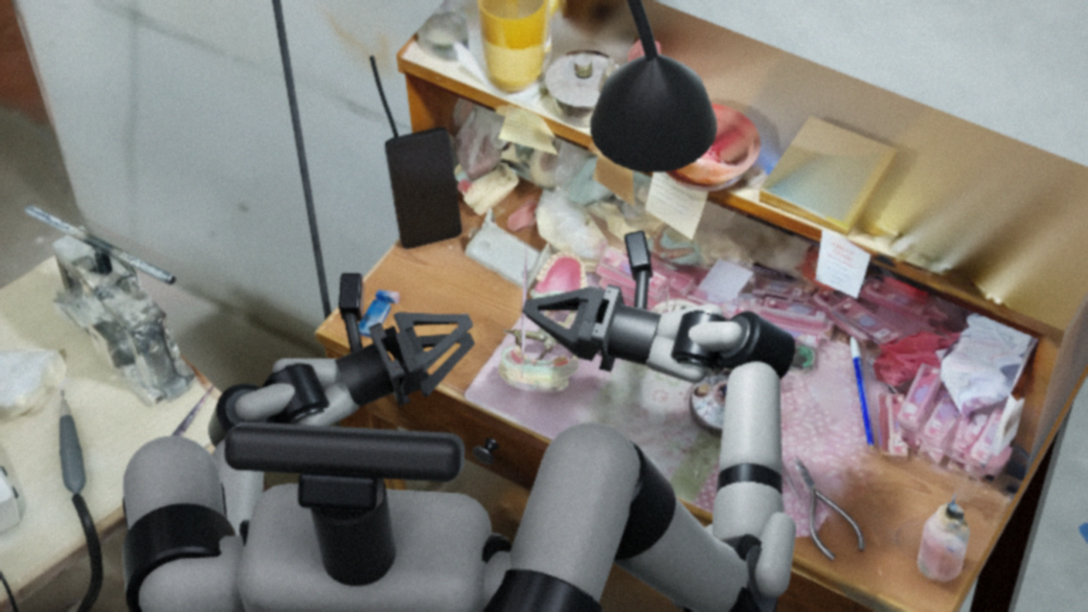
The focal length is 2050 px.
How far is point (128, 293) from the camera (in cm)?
243.5
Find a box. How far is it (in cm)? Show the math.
Location: (828, 156)
Edges: (782, 157), (875, 194)
Apparent size = √((875 - 782)² + (194 - 157)²) = 100 px
Actual size ≈ 10.5 cm
Distance from the camera = focal length × actual size / apparent size = 2050 × 10.5 / 100 = 215.2 cm
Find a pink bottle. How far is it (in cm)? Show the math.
Location: (934, 554)
Edges: (920, 543), (964, 552)
Apparent size = √((964 - 920)² + (552 - 543)²) = 45 px
Actual size ≈ 4.6 cm
Distance from the camera = focal length × actual size / apparent size = 2050 × 4.6 / 45 = 209.6 cm
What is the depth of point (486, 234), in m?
2.463
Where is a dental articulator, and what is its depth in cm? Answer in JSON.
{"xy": [510, 352], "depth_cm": 228.8}
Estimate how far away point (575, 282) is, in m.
2.348
